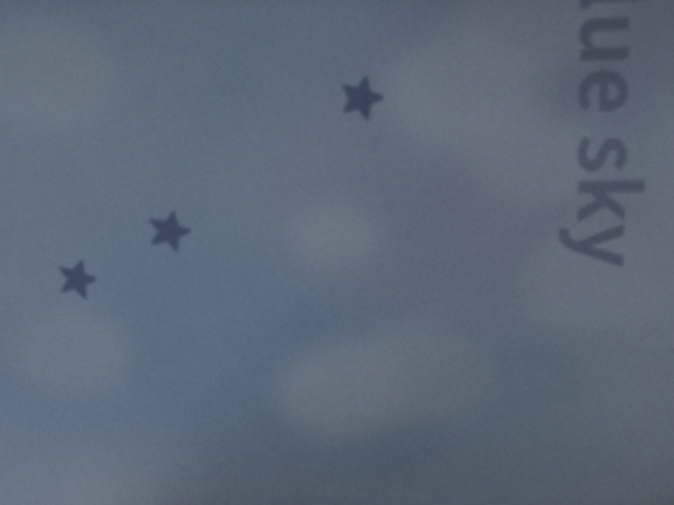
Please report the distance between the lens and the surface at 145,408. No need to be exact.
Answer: That's 0.12 m.
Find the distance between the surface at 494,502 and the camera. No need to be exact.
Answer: 0.12 m, roughly.
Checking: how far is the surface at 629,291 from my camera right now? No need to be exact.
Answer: 0.11 m or so.
